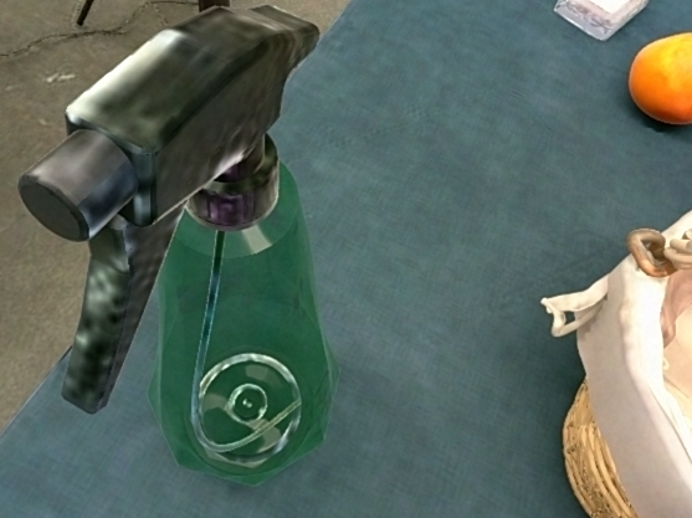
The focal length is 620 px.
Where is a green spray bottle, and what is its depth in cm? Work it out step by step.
Location: (271, 389)
Endpoints: (158, 349), (319, 311)
Apparent size = sqrt((319 - 158)^2 + (349 - 311)^2) = 165 px
Real size: about 6.3 cm
Depth = focal length * real size / apparent size = 620 * 6.3 / 165 = 23.7 cm
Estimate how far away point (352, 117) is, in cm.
50.7
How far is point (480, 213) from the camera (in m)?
0.468
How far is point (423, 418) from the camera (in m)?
0.378
